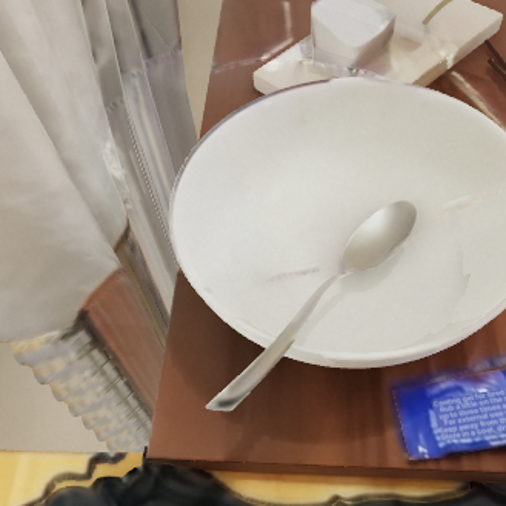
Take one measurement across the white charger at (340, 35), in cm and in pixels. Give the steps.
Physical span ≈ 6.3 cm
Edge pixels: (310, 35), (393, 35)
Apparent span = 393 - 310 = 83 px
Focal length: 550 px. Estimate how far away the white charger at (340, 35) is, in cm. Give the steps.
Distance = focal length × physical span / apparent span = 550 × 6.3 / 83 = 41.7 cm
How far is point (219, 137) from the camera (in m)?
0.303
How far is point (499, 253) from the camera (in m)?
0.269
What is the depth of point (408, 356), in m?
0.220
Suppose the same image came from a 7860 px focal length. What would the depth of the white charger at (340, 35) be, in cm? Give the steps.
Distance = focal length × physical span / apparent span = 7860 × 6.3 / 83 = 596.6 cm
